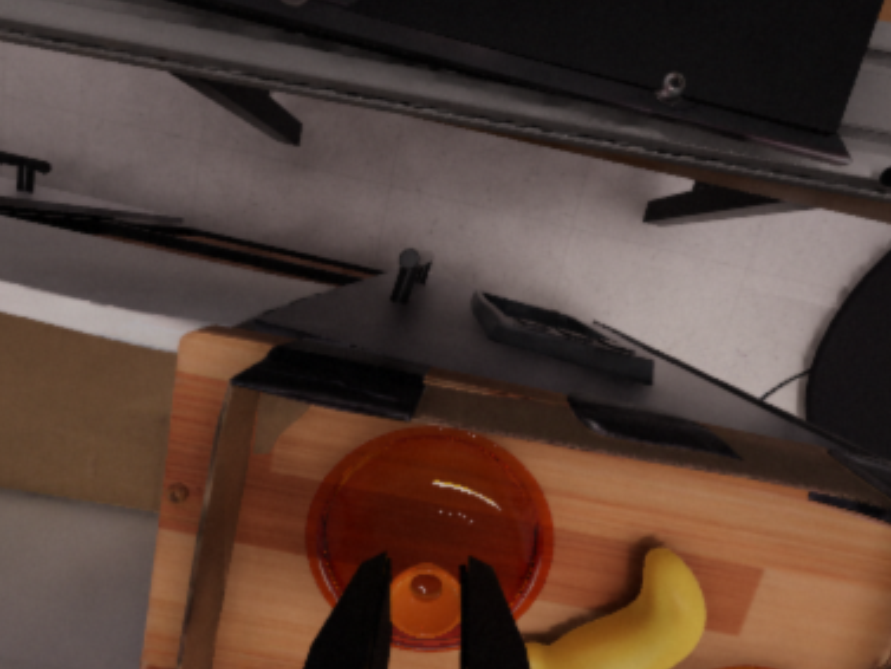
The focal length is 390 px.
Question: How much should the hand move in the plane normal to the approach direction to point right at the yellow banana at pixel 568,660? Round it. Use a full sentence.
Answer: The alignment correction needed for the yellow banana at pixel 568,660 in the tool frame is 5 cm to the right and 4 cm down.

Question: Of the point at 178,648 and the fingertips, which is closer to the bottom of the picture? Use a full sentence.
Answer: The point at 178,648 is nearer the bottom of the picture than the fingertips.

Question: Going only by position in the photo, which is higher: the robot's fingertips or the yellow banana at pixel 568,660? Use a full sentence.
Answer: In the photo, the robot's fingertips appear higher than the yellow banana at pixel 568,660.

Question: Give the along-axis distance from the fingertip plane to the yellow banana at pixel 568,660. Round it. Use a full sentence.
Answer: The gripper's remaining advance to be level with the yellow banana at pixel 568,660 is 1 cm.

